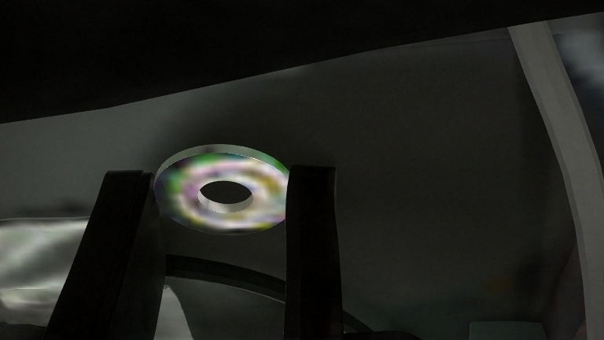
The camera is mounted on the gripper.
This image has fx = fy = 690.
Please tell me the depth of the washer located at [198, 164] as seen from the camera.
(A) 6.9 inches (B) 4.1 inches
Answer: B
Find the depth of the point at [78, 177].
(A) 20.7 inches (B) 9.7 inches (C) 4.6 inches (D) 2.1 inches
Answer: C
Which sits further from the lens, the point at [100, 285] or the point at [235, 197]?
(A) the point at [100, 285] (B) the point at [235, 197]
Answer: B
